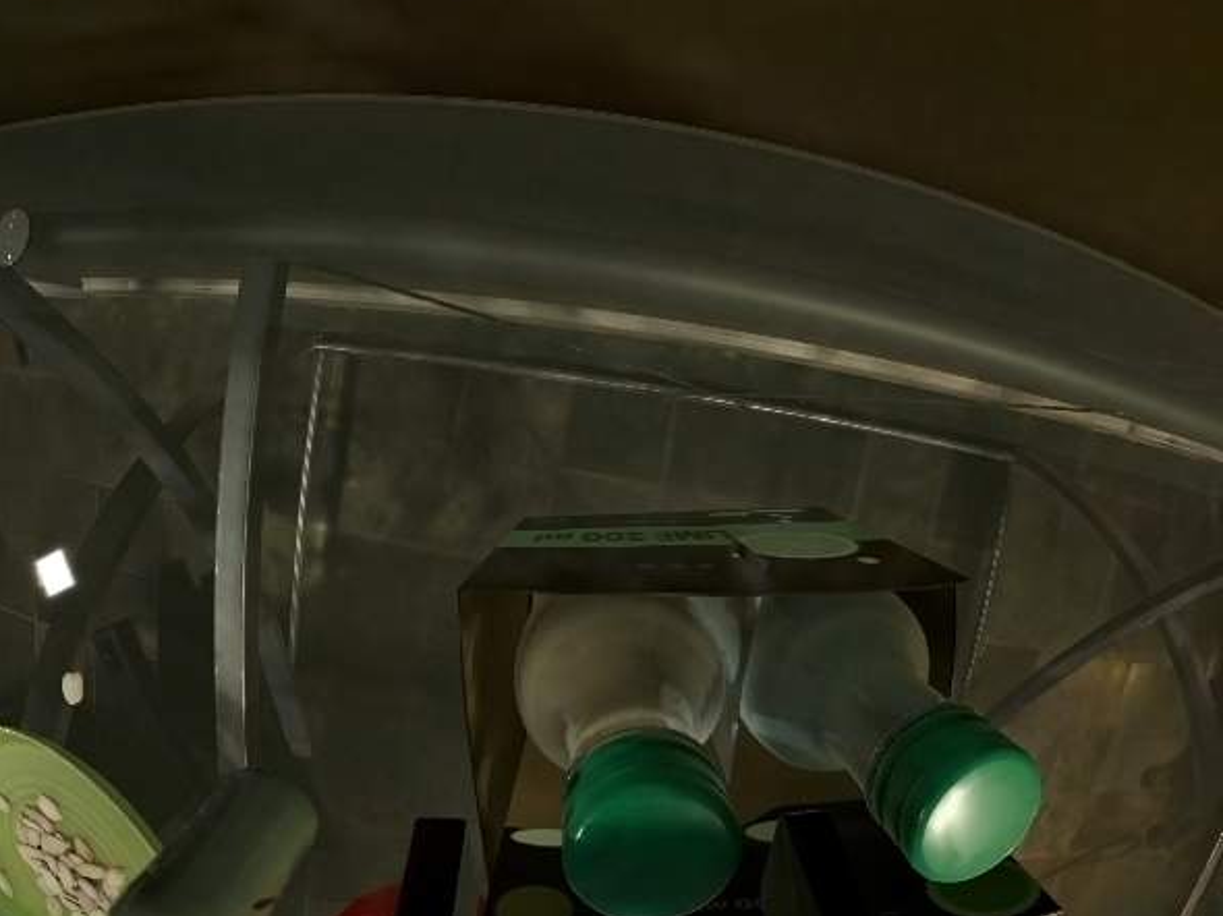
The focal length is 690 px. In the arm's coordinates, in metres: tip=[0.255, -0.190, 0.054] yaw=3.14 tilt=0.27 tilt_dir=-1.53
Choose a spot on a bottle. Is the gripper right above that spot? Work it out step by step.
Bottle: at (235, 883)
Going straight down, the gripper lands at: (620, 821)
Offset right in the picture ≈ -0.121 m
Offset up in the picture ≈ -0.087 m
Picture right, in the arm's axes = (cos(yaw), sin(yaw)) = (cos(3.14), sin(3.14)) = (-1.000, 0.002)
Picture up, in the arm's axes = (-sin(yaw), cos(yaw)) = (-0.002, -1.000)
Move = offset right * picture right + offset up * picture up = -0.121 * (-1.000, 0.002) + (-0.087) * (-0.002, -1.000) = (0.121, 0.087) m
New position = tip + move = (0.255, -0.190) + (0.121, 0.087) = (0.376, -0.103) m
Distance to move = sqrt(0.121^2 + 0.087^2) = 0.149 m
Lined up (within 0.02 m)? 0.149 >= 0.02, so no
